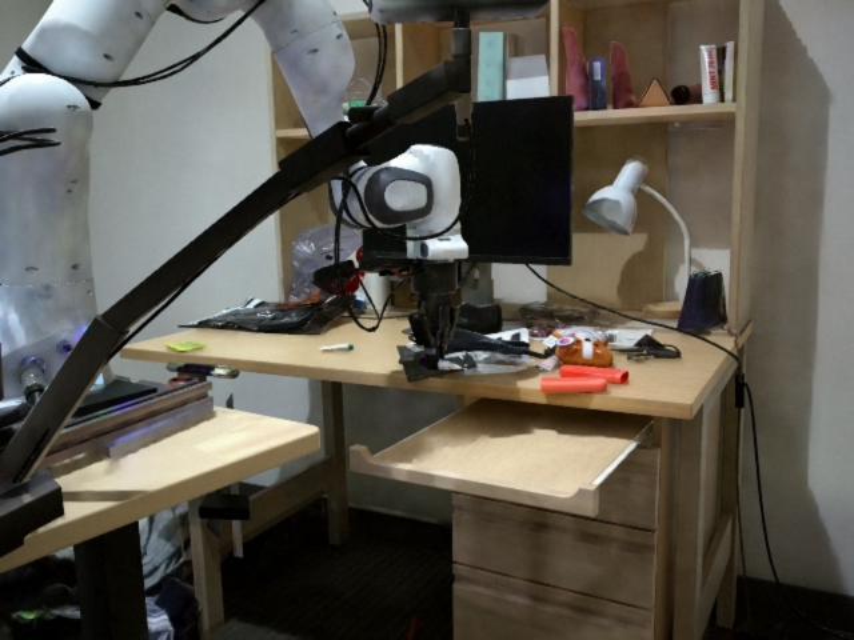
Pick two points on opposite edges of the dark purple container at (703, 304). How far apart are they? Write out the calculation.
True span ≈ 13.8 cm
Edges: (701, 331), (707, 270)
Apparent span = √((707 - 701)² + (331 - 270)²) = 61 px
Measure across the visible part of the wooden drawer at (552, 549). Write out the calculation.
True span ≈ 38.4 cm
Edges: (452, 531), (656, 569)
Apparent span = √((656 - 452)² + (569 - 531)²) = 208 px
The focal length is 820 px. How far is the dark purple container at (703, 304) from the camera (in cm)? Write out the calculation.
Distance from the camera = focal length · true span / apparent span = 820 · 13.8 / 61 = 185.5 cm
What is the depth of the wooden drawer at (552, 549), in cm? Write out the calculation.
Distance from the camera = focal length · true span / apparent span = 820 · 38.4 / 208 = 151.4 cm
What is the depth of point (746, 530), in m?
2.03
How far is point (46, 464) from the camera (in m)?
0.81
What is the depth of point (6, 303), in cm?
99.5
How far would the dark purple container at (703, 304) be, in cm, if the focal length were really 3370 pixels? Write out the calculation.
Distance from the camera = focal length · true span / apparent span = 3370 · 13.8 / 61 = 762.4 cm
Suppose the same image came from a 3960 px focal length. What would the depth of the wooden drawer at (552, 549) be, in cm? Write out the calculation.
Distance from the camera = focal length · true span / apparent span = 3960 · 38.4 / 208 = 731.1 cm
